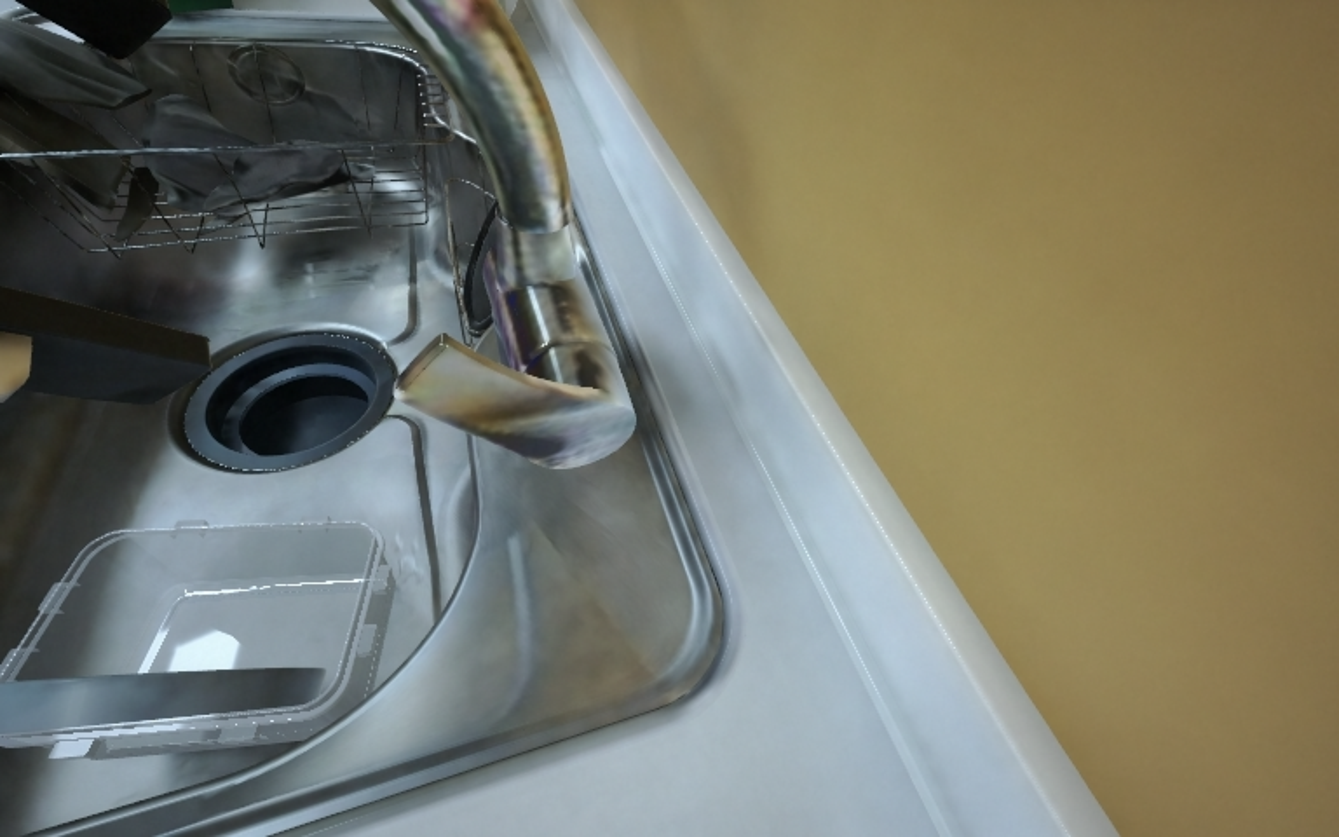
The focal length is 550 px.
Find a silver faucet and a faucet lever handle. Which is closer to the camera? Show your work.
Silver faucet: pixel (520, 267), depth ≈ 24.8 cm
Faucet lever handle: pixel (553, 414), depth ≈ 19.9 cm
Compare the depths: 19.9 < 24.8
Closer to the camera: faucet lever handle
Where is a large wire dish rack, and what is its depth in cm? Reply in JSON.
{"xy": [30, 157], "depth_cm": 43.0}
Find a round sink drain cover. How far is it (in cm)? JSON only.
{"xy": [79, 700], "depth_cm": 23.8}
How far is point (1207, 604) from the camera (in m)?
0.128
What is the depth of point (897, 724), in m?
0.225
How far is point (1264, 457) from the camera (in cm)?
11.4
